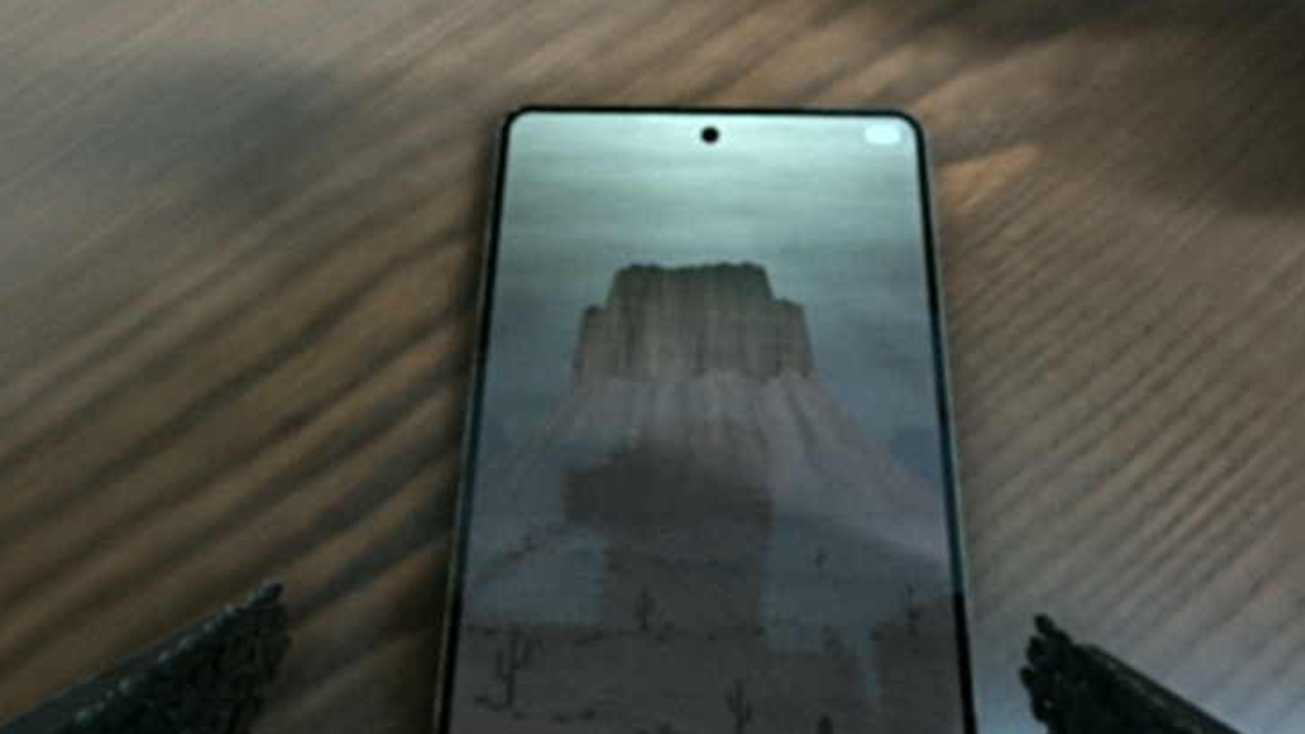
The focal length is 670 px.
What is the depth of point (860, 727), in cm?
9.4
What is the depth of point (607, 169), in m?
0.120
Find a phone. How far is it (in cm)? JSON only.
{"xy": [715, 566], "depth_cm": 10.1}
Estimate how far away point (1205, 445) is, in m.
0.112
